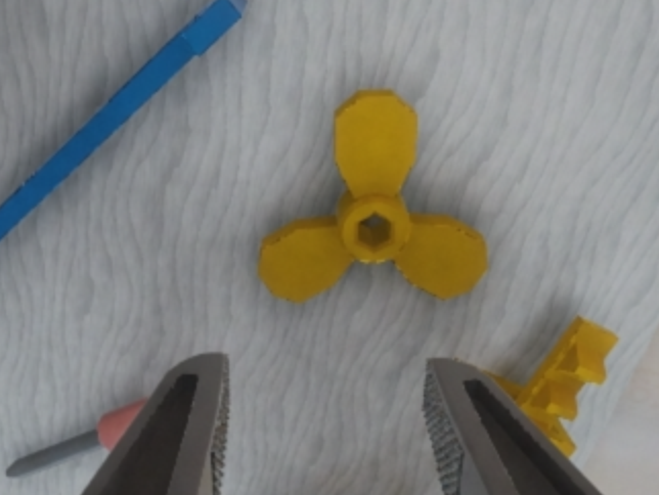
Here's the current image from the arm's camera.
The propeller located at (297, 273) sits twenty centimetres from the camera.
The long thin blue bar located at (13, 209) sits nineteen centimetres from the camera.
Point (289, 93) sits nineteen centimetres from the camera.
